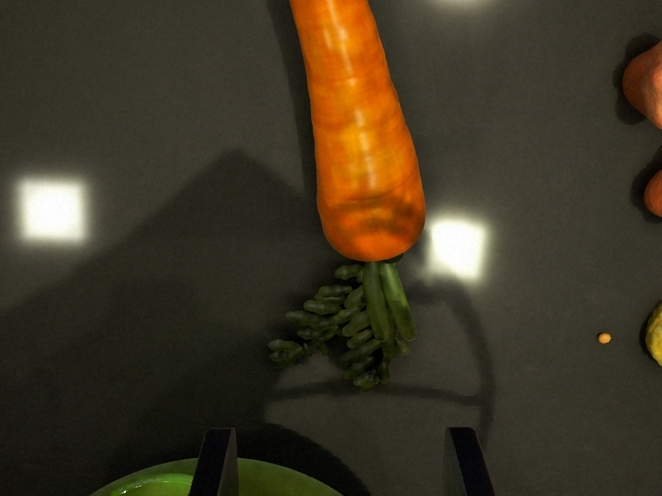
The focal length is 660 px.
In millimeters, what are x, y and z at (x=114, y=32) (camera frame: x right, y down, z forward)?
(-80, -80, 246)

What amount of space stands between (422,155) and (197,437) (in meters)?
0.167

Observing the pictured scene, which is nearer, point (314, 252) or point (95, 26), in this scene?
point (95, 26)

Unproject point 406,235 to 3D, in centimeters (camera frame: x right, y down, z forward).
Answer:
(2.7, -0.4, 23.7)

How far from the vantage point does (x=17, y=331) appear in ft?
0.951

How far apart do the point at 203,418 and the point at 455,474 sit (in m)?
0.188

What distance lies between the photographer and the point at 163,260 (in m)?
0.278

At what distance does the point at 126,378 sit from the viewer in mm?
299

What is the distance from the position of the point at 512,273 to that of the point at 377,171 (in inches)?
3.73

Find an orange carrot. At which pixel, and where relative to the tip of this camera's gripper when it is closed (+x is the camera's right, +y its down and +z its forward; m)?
[353, 140], offset (0.005, -0.085, 0.052)

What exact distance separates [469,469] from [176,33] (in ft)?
0.612

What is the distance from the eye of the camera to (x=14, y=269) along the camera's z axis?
27.9 cm

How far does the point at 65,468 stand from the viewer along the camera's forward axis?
316mm

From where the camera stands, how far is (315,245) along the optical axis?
27.7cm

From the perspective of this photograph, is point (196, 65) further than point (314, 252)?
No

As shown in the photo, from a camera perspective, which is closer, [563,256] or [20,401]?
[563,256]

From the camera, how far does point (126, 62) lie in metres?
0.250

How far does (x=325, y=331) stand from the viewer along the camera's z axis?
0.284 m
